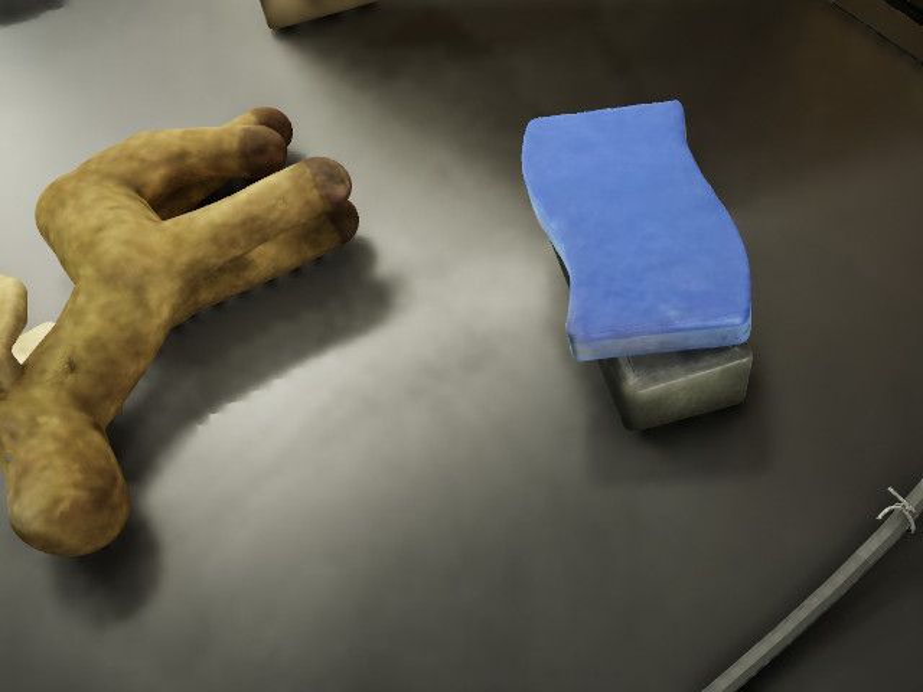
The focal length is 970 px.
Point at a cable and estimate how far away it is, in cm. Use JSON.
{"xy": [815, 607], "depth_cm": 32.2}
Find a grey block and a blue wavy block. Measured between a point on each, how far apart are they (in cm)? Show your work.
Grey block: pixel (679, 374), depth: about 35.8 cm
Blue wavy block: pixel (652, 291), depth: about 35.7 cm
Offset in the image plane: about 3.2 cm
Depth offset = 35.8 - 35.7 = 0.1 cm
Straight-line distance = sqrt(offset in the image plane^2 + depth offset^2) = sqrt(3.2^2 + 0.1^2) = 3.2 cm
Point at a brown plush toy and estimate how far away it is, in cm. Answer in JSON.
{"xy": [111, 248], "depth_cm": 38.0}
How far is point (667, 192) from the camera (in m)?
0.380
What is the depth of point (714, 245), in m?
0.365
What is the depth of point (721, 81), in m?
0.486
